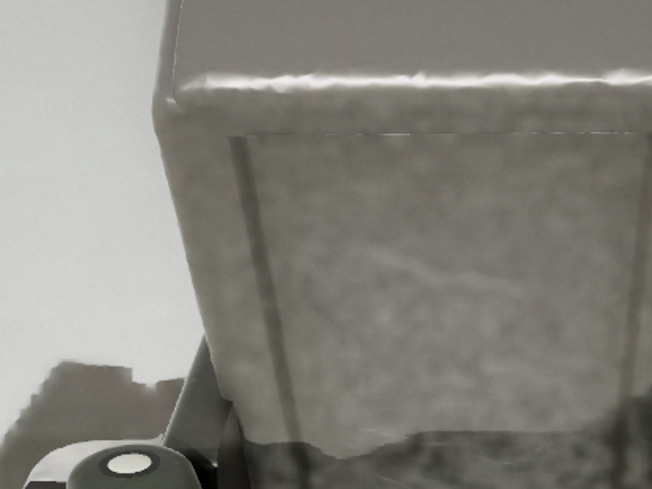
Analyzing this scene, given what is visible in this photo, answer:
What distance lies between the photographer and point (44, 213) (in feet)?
0.70

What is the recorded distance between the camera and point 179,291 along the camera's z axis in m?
0.23

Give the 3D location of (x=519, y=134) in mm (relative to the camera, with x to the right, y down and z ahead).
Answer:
(16, -9, 153)

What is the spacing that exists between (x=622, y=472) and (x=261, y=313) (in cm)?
4.9

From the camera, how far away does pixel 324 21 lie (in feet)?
0.49

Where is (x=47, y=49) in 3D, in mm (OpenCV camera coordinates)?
(-28, -20, 190)

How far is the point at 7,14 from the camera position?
18.6 centimetres

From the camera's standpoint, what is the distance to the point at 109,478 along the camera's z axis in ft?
0.55

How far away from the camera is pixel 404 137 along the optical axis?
154 millimetres

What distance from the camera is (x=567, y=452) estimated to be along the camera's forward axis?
0.20m

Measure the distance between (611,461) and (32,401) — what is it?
0.287ft

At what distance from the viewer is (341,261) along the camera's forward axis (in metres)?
0.17

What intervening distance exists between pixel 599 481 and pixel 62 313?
72 mm

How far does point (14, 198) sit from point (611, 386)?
2.86 inches

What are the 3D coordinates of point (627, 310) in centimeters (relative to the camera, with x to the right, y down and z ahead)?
(2.9, 0.6, 17.4)

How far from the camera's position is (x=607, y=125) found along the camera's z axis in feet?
0.49
